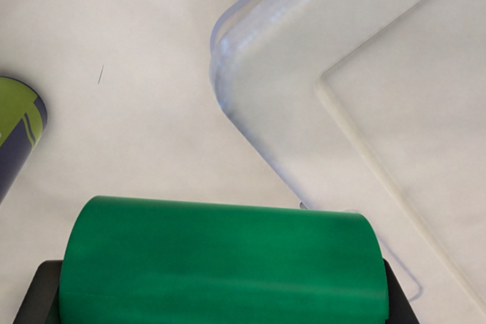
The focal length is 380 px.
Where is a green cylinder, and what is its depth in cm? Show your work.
Pixel: (224, 279)
Opposite edges: (63, 259), (388, 293)
Size in pixels = sqrt((388 - 63)^2 + (293 - 259)^2) = 327 px
True size: about 5.9 cm
Distance from the camera = focal length * true size / size in pixels = 380 * 5.9 / 327 = 6.9 cm
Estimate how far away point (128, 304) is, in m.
0.07
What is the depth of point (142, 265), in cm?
7.1
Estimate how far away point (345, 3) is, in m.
0.10
